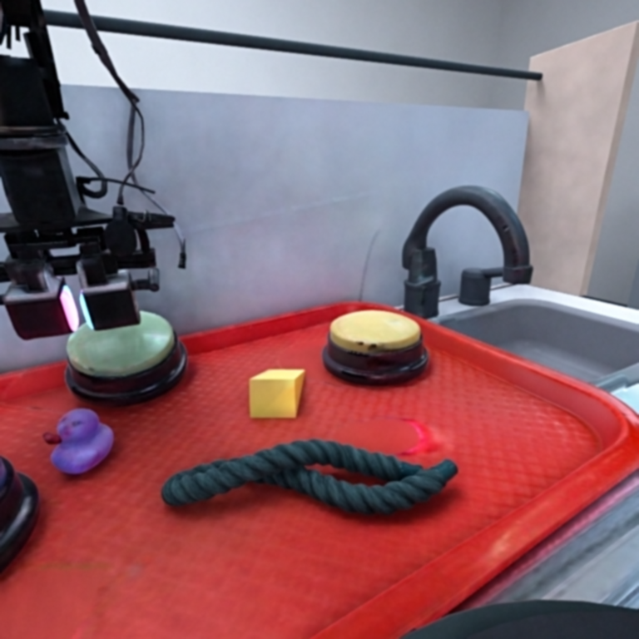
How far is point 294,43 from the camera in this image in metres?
0.322

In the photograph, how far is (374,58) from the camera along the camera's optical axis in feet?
1.181

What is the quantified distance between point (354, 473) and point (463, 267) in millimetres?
395

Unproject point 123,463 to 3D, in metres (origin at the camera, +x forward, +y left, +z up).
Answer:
(0.214, 0.112, -0.083)

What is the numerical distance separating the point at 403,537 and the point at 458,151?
43.7 centimetres

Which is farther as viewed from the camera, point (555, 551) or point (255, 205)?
point (255, 205)

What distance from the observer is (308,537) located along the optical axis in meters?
0.163

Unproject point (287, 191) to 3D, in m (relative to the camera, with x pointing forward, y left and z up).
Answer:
(0.368, 0.032, 0.126)

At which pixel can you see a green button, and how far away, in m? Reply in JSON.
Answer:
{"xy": [96, 375], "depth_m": 0.259}

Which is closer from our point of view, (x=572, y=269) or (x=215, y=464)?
(x=215, y=464)

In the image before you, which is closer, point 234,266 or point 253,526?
point 253,526

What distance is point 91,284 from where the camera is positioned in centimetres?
23.0

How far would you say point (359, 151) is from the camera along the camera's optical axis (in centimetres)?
39.2

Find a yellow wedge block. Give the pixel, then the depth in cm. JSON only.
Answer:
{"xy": [268, 398], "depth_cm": 24.8}

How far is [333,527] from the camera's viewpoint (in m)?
0.167

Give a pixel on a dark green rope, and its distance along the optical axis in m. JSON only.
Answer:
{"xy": [265, 469], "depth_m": 0.178}

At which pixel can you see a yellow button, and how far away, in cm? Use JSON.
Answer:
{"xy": [369, 355], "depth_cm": 27.5}

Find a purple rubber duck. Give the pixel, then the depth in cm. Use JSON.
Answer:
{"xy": [77, 424], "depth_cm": 19.9}

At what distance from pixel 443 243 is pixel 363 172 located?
0.503ft

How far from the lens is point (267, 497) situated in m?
0.185

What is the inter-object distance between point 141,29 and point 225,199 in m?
0.130

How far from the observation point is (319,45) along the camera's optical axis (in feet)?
1.091

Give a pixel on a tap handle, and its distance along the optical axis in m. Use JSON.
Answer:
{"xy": [479, 292], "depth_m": 0.455}
